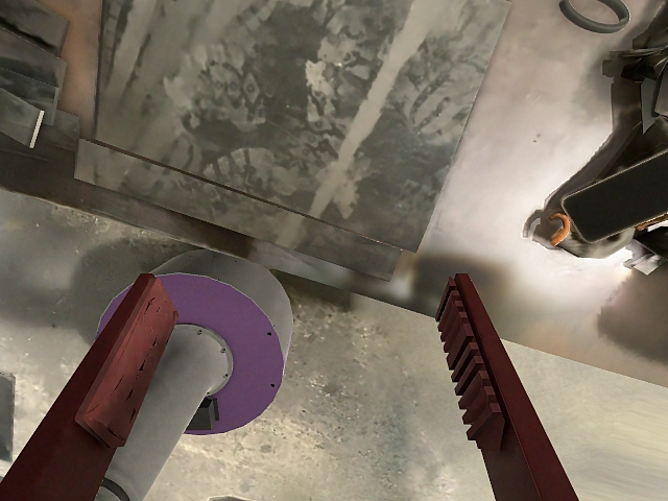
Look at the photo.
Looking down the gripper's axis, the fingertips are behind the long grey strip near (x=366, y=222) by 309 millimeters.
The straight-line distance between the gripper tips and the spot at (x=331, y=106) is 388 millimeters.
Measured left/right from the fingertips, the long grey strip near (x=366, y=222) sits 59 millimeters right.
With respect to the gripper tips, the lateral displacement of the spot at (x=337, y=185) is 15 millimeters right.
Depth-wise, along the approach, the spot at (x=319, y=248) lies in front of the fingers by 290 millimeters.
